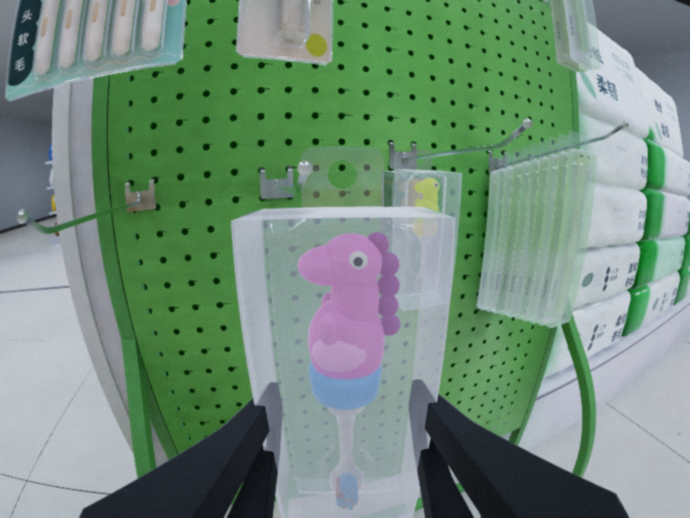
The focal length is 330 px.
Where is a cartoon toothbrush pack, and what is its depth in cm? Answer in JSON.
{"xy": [349, 320], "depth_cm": 7.5}
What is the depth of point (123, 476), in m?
0.513
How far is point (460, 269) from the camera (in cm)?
36.5
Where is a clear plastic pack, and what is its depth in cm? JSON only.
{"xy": [582, 38], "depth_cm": 17.6}
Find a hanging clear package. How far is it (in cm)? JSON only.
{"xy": [566, 272], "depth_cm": 25.0}
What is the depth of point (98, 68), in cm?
12.1
